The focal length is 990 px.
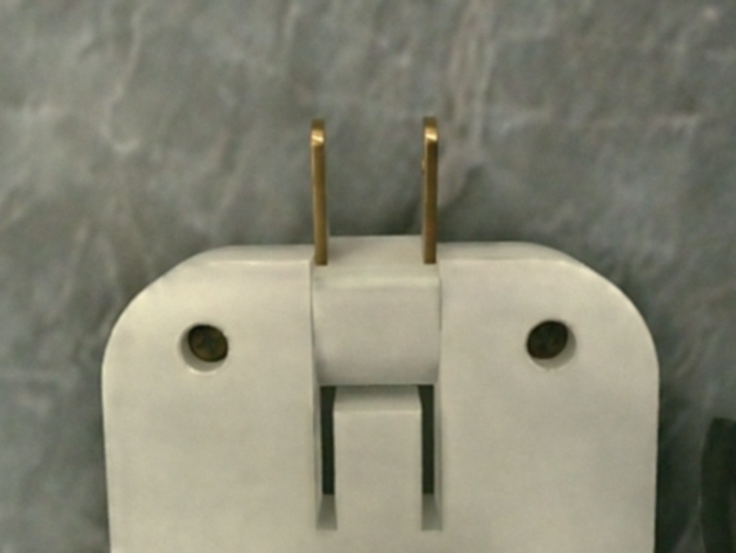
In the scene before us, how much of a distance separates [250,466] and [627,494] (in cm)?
4.4

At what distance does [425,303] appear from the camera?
0.370ft

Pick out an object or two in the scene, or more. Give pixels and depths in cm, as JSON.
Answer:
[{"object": "white flat square plug", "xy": [416, 535], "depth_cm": 11.8}]

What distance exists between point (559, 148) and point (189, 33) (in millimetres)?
49

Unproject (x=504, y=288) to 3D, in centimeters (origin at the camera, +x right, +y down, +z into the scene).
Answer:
(1.5, 0.1, 11.4)

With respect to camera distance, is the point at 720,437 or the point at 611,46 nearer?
the point at 720,437

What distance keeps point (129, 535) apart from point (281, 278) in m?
0.04

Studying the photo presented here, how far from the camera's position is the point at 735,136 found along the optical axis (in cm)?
12.7

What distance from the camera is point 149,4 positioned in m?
0.12

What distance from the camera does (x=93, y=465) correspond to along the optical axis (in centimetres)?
13.4

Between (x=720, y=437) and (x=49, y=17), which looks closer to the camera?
(x=720, y=437)

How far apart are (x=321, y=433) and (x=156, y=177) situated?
3.9 centimetres

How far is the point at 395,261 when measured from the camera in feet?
0.39

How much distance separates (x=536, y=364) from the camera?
0.12 metres

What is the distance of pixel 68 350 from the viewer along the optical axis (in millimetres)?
131

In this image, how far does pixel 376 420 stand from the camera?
4.56 inches

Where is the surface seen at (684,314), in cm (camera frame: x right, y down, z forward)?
(4.1, 0.5, 13.0)
